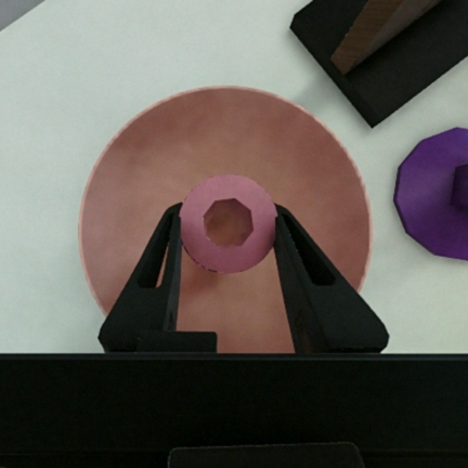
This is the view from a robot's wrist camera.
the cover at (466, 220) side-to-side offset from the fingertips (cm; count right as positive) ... 17.6
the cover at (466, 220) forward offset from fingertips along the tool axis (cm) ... 4.1
